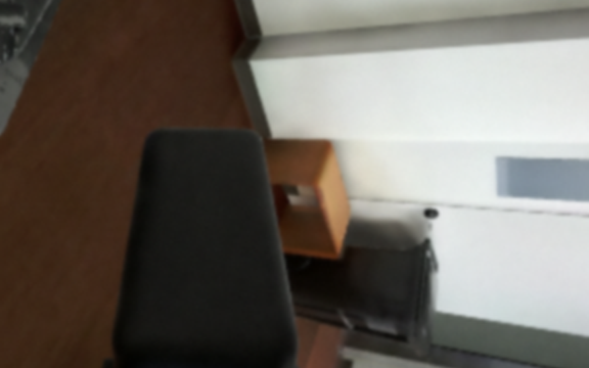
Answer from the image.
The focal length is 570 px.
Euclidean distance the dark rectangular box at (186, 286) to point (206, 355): 0.8 inches.
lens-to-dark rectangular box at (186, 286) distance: 6.1 inches.
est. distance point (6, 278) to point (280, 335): 72.6 inches.
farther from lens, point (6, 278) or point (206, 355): Point (6, 278).
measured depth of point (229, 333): 5.8 inches.
